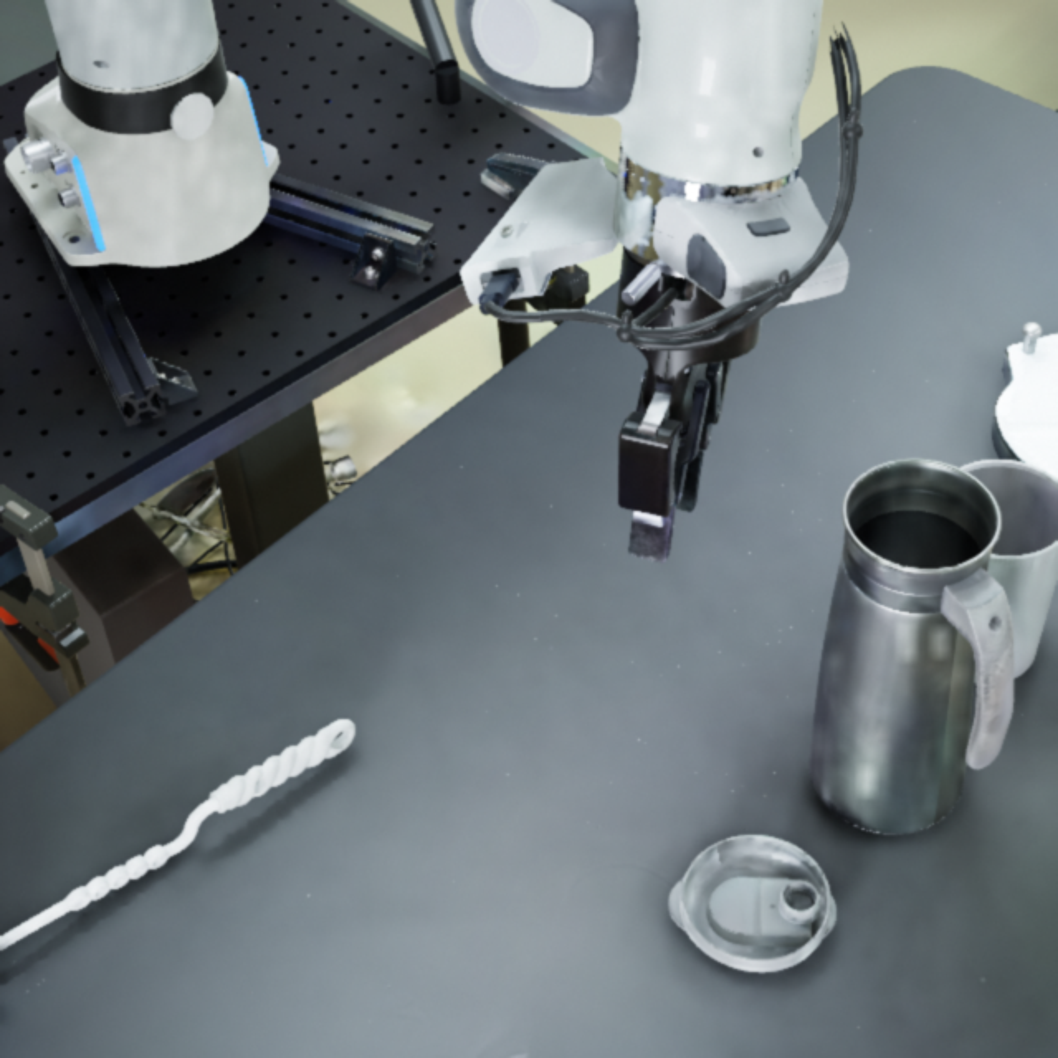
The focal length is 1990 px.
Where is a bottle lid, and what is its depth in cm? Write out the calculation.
Pixel: (757, 906)
Endpoints: (704, 851), (808, 955)
Size in the image = √((808 - 704)² + (955 - 851)²) = 147 px
Actual size ≈ 8.8 cm
Distance from the camera = focal length × actual size / size in the image = 1990 × 8.8 / 147 = 119.1 cm
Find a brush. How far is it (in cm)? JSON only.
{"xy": [323, 748], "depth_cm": 122.9}
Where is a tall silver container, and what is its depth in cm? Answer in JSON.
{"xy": [888, 748], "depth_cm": 113.2}
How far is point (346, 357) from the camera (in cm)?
146.7
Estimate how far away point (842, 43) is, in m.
0.933
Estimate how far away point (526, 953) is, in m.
1.150
